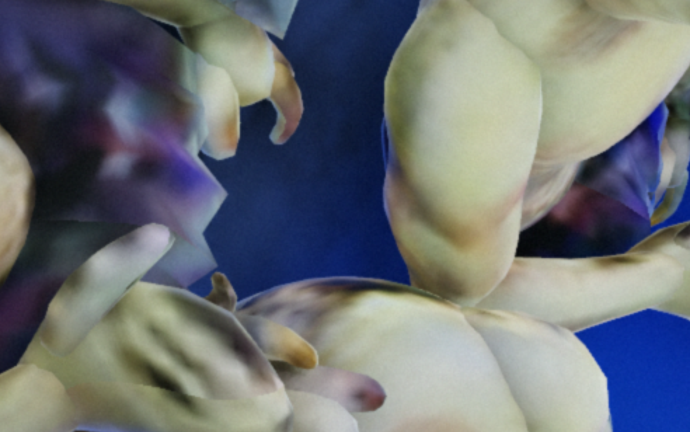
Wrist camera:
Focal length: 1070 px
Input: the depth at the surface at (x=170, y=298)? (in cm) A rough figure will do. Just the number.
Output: 10
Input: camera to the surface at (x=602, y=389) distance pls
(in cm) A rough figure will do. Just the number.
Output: 15
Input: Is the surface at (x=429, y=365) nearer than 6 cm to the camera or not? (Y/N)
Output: N
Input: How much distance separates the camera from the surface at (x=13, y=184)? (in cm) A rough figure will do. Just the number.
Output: 13
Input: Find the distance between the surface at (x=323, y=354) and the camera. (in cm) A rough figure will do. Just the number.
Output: 13
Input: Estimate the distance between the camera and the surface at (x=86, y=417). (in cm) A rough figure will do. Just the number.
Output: 11
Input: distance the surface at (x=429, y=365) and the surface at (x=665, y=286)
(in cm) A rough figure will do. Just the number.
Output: 6
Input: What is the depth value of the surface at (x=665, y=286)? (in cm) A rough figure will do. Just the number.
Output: 17
